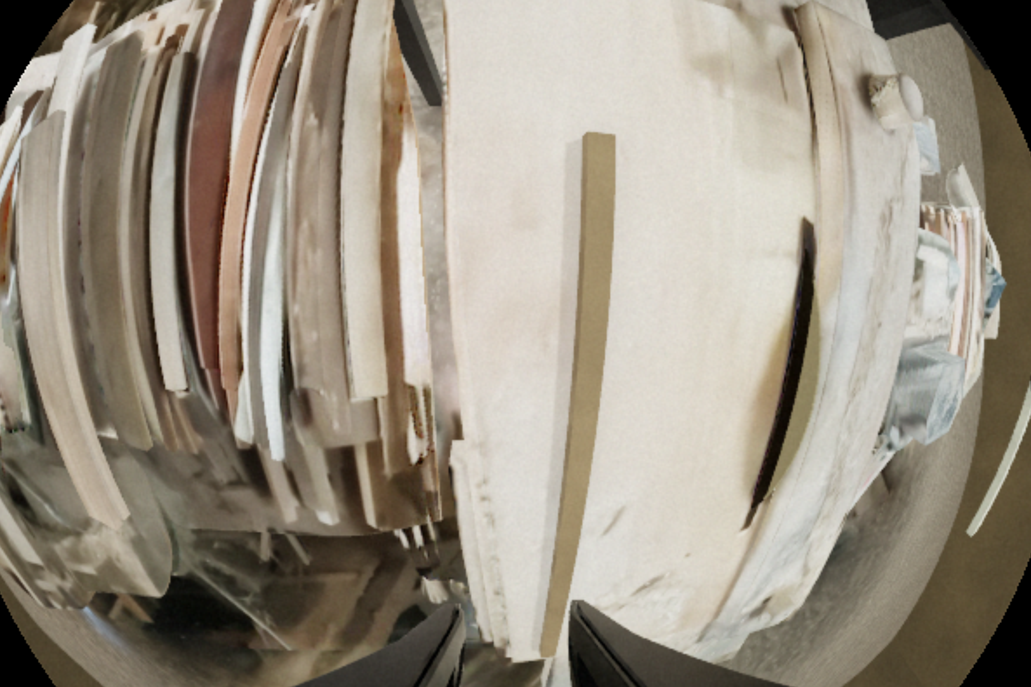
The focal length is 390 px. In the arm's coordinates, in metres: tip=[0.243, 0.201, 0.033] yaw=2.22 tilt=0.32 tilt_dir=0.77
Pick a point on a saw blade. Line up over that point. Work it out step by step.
Saw blade: pixel (805, 374)
Going straight down, the gripper lands at: (506, 465)
Error right in the picture ≈ 0.151 m
Error up in the picture ≈ 0.046 m
Picture right, in the arm's axes = (cos(yaw), sin(yaw)) = (cos(2.22), sin(2.22)) = (-0.605, 0.797)
Picture up, in the arm's axes = (-sin(yaw), cos(yaw)) = (-0.797, -0.605)
Move = error right · picture right + error up · picture up = 0.151 · (-0.605, 0.797) + 0.046 · (-0.797, -0.605) = (-0.128, 0.093) m
Goal = tip + move = (0.243, 0.201) + (-0.128, 0.093) = (0.115, 0.294) m
Distance to move = √((-0.128)² + 0.093²) = 0.158 m
Lined up already (within 0.02 m)? 0.158 ≥ 0.02, so no
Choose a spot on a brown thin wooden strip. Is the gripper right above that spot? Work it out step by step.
Brown thin wooden strip: pixel (578, 453)
Going straight down, the gripper lands at: (506, 465)
Error right in the picture ≈ 0.030 m
Error up in the picture ≈ 0.012 m
Picture right, in the arm's axes = (cos(yaw), sin(yaw)) = (cos(2.22), sin(2.22)) = (-0.605, 0.797)
Picture up, in the arm's axes = (-sin(yaw), cos(yaw)) = (-0.797, -0.605)
Move = error right · picture right + error up · picture up = 0.030 · (-0.605, 0.797) + 0.012 · (-0.797, -0.605) = (-0.028, 0.017) m
Goal = tip + move = (0.243, 0.201) + (-0.028, 0.017) = (0.215, 0.218) m
Distance to move = √((-0.028)² + 0.017²) = 0.033 m
Lined up (within 0.02 m)? 0.033 ≥ 0.02, so no
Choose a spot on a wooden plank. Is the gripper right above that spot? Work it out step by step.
Wooden plank: pixel (96, 501)
Going straight down, the gripper lands at: (506, 465)
Error right in the picture ≈ -0.342 m
Error up in the picture ≈ -0.065 m
Picture right, in the arm's axes = (cos(yaw), sin(yaw)) = (cos(2.22), sin(2.22)) = (-0.605, 0.797)
Picture up, in the arm's axes = (-sin(yaw), cos(yaw)) = (-0.797, -0.605)
Move = error right · picture right + error up · picture up = -0.342 · (-0.605, 0.797) + (-0.065) · (-0.797, -0.605) = (0.259, -0.233) m
Goal = tip + move = (0.243, 0.201) + (0.259, -0.233) = (0.502, -0.032) m
Distance to move = √(0.259² + (-0.233)²) = 0.348 m
Lined up (within 0.02 m)? 0.348 ≥ 0.02, so no
